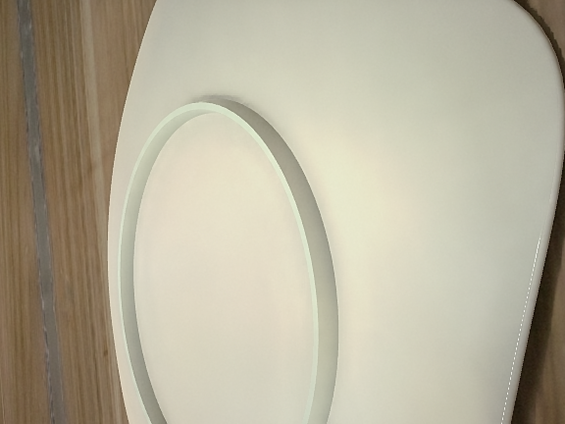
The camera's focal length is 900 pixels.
Less than 0.14 m between the lens and the spot at pixel 482,47? -> Nope
distance camera the spot at pixel 561,328
Reply in plain English. -> I'd say 0.198 m.
the depth at the spot at pixel 306,238? Reply in plain English. -> It's 0.226 m away.
Does the spot at pixel 508,295 appear deeper in the image than the spot at pixel 49,97? -> Nope
